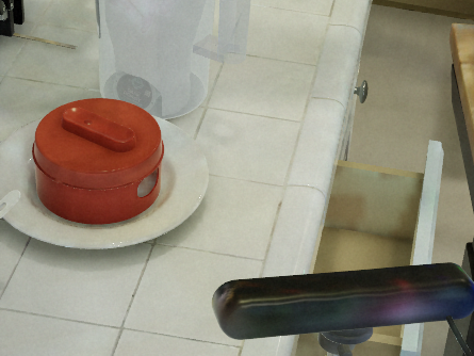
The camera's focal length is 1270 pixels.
Q: Am I right that the red round container located at (123,144) is wider than 0.2 m? Write 1 for yes and 0 for no.
A: 0
